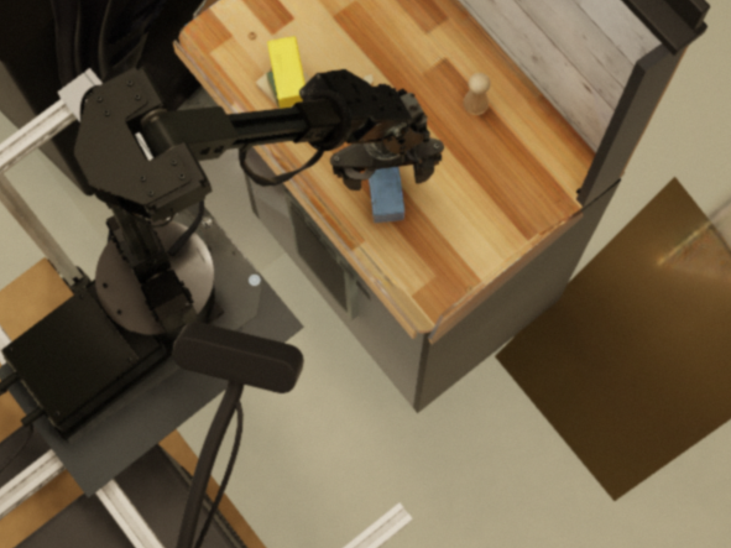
From the lens, point (104, 38) is about 1.63m away.
From the lens, point (130, 329) is about 1.32m away.
From the lens, point (494, 67) is about 1.50m away.
From the lens, point (173, 419) is about 1.39m away.
From the lens, point (89, 46) is about 1.61m away.
